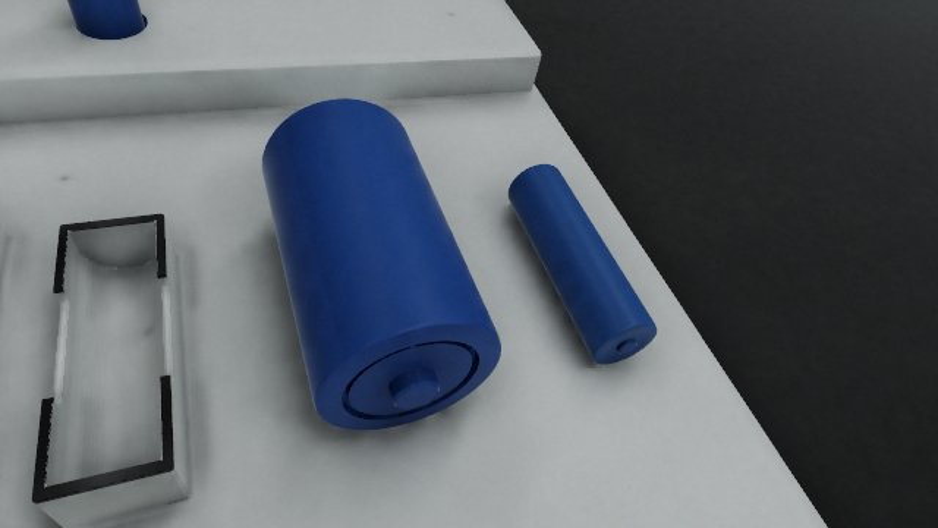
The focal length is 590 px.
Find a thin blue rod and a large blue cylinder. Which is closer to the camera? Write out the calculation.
Thin blue rod: pixel (562, 225), depth ≈ 13.5 cm
Large blue cylinder: pixel (346, 172), depth ≈ 10.8 cm
Compare the depths: 10.8 < 13.5
Closer to the camera: large blue cylinder
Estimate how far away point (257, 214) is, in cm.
14.2
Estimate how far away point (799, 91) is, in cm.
23.9
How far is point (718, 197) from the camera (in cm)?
18.7
